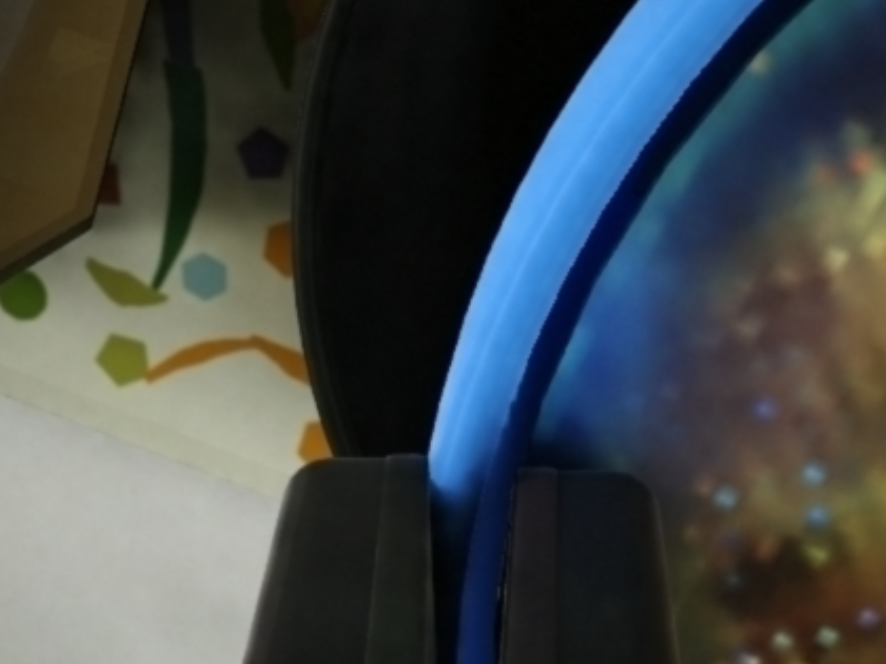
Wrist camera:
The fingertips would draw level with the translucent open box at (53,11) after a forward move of 13 cm.
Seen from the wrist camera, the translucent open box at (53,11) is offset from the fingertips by 5 cm left.
